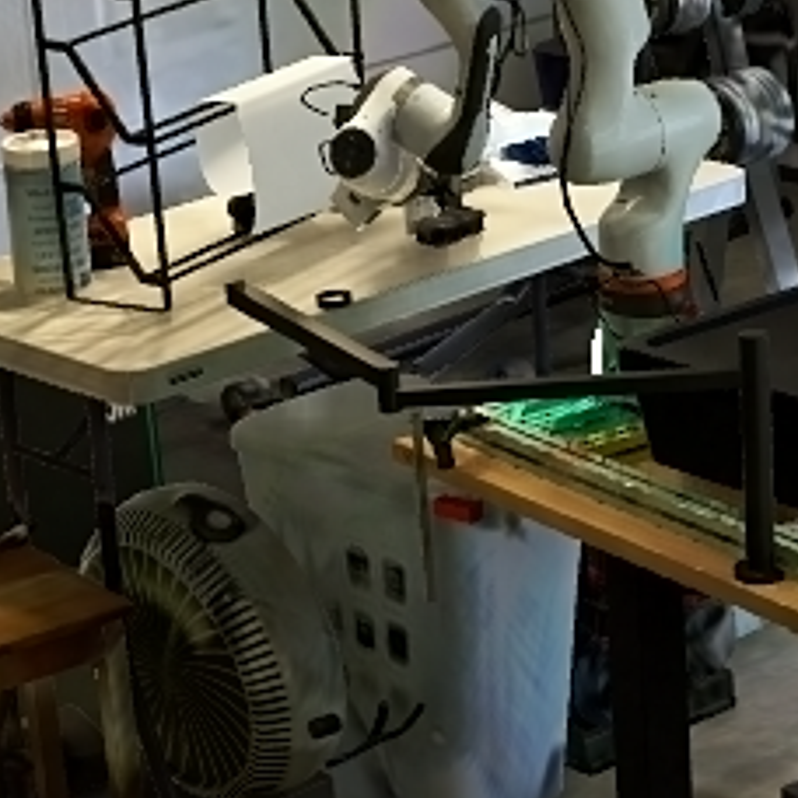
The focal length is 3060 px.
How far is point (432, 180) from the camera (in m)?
4.388
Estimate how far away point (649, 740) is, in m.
3.765
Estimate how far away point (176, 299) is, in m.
4.284
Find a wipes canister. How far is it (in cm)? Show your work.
Position in the image: (40, 232)
Edge pixels: (26, 171), (41, 296)
Size in the image = sqrt((41 - 26)^2 + (296 - 171)^2) = 126 px
True size ≈ 17.8 cm
Distance = focal length * true size / size in the image = 3060 * 17.8 / 126 = 432.3 cm
